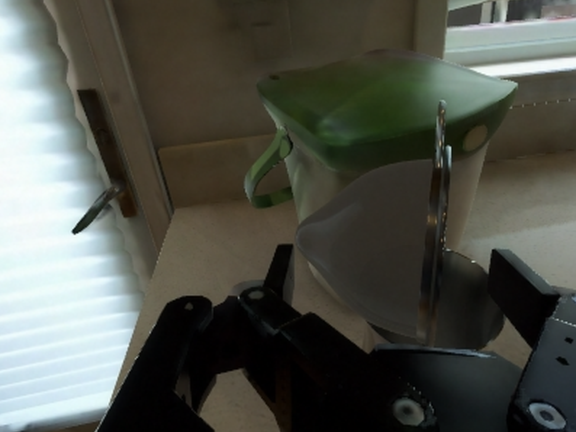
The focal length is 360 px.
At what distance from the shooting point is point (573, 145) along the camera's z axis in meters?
0.657

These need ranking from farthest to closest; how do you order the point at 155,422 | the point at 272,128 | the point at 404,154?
1. the point at 272,128
2. the point at 404,154
3. the point at 155,422

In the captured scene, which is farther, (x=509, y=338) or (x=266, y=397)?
(x=509, y=338)

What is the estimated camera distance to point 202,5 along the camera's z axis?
0.488 meters

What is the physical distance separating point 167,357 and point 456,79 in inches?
14.63

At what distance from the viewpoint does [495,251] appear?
0.144 m

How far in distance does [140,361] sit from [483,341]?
18.3 centimetres

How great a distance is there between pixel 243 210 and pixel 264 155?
277 millimetres

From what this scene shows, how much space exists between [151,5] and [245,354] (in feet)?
1.742

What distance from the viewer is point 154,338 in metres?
0.099

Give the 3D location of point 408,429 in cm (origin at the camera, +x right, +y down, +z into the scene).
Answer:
(2.1, 3.7, 6.6)

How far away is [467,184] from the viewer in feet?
1.146

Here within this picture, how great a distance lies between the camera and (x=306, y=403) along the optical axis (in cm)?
10.0

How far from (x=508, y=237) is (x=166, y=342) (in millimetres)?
495

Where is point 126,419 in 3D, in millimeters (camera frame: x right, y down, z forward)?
(-30, 39, 77)

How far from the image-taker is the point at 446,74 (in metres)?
0.359

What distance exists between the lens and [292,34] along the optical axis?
1.702 ft

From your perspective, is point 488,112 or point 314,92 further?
point 314,92

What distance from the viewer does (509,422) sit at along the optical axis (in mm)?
69

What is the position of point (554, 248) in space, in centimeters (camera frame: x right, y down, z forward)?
(34.3, 4.1, 43.6)

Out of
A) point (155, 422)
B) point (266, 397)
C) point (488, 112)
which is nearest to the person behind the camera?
point (155, 422)

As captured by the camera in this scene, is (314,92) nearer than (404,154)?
No

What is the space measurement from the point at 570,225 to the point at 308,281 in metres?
0.376
